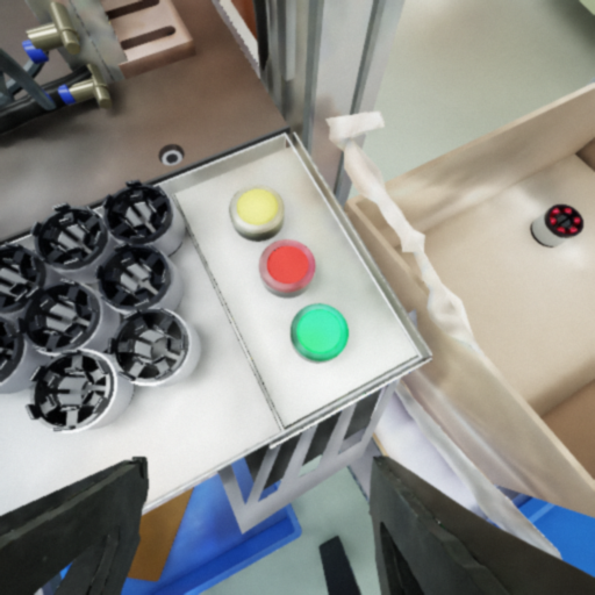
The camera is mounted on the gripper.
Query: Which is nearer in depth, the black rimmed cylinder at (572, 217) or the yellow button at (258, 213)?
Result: The yellow button
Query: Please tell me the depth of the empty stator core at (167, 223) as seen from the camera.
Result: Approx. 0.170 metres
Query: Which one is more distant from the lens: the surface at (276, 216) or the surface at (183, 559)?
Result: The surface at (183, 559)
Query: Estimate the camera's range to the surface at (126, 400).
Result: Approx. 0.159 metres
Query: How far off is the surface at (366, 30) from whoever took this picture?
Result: Approx. 0.182 metres
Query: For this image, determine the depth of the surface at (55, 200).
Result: Approx. 0.182 metres
